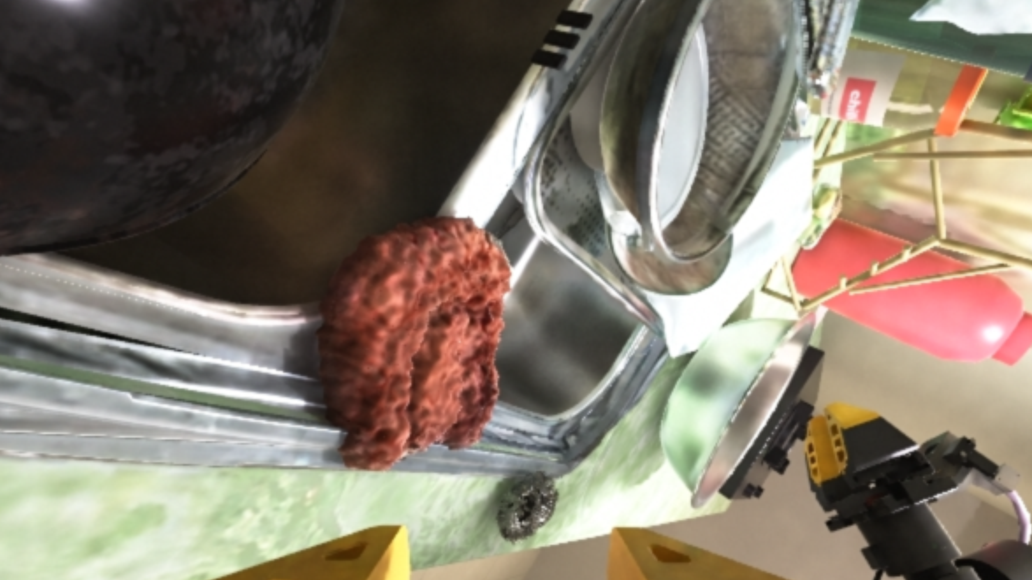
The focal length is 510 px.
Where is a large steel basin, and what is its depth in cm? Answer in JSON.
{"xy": [711, 412], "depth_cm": 52.7}
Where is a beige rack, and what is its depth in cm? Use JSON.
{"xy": [832, 159], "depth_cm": 52.4}
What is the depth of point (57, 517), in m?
0.163
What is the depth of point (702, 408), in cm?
53.6
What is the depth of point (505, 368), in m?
0.494
